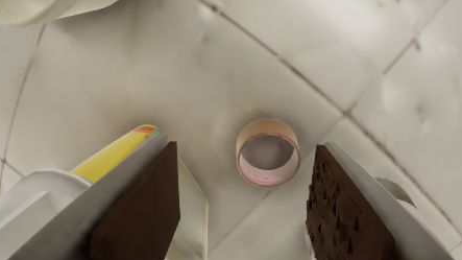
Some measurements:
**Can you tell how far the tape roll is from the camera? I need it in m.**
~0.155 metres.

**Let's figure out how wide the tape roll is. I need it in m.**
~0.030 metres.

